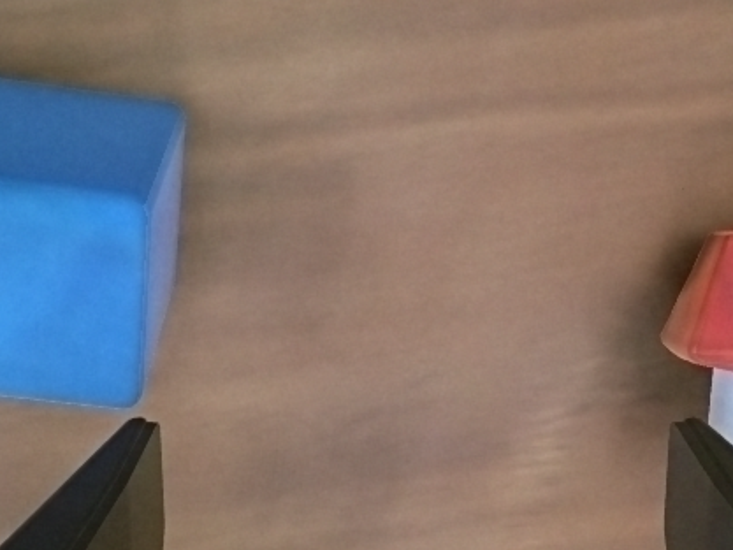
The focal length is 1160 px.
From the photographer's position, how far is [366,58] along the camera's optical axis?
14.9cm

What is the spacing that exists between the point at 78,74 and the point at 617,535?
0.11 m

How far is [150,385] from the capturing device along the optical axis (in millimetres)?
174

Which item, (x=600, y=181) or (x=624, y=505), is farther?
(x=624, y=505)

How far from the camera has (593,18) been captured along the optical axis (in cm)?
14.6

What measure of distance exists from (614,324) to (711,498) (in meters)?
0.08

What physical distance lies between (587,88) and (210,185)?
52mm

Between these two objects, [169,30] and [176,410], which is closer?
[169,30]

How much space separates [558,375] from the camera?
173mm

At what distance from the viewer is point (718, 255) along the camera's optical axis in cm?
14.9

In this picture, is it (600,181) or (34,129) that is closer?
(34,129)

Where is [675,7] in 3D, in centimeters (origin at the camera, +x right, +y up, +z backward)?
(3.9, 3.4, -14.5)

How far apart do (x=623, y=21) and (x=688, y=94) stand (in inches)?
0.54

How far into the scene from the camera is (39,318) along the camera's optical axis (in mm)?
132

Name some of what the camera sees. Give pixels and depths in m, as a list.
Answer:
- blue block (6, 224): 0.126 m

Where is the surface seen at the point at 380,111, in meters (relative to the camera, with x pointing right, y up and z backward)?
(0.002, 0.022, -0.152)

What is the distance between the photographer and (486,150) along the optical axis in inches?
6.10

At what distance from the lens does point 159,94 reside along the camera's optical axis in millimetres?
151
